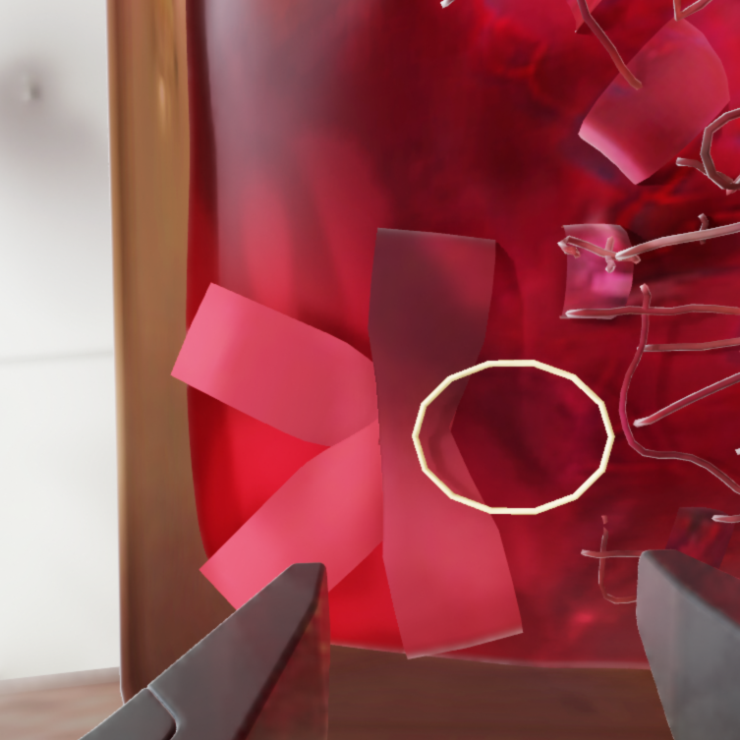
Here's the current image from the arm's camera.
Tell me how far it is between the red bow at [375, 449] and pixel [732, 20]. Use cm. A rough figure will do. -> 8 centimetres
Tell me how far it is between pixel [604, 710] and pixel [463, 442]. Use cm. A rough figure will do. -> 7 centimetres
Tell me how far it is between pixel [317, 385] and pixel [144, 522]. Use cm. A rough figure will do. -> 6 centimetres
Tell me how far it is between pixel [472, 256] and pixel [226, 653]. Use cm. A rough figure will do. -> 7 centimetres
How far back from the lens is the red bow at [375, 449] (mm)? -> 138 millimetres
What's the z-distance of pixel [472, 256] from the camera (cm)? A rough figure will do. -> 13 centimetres
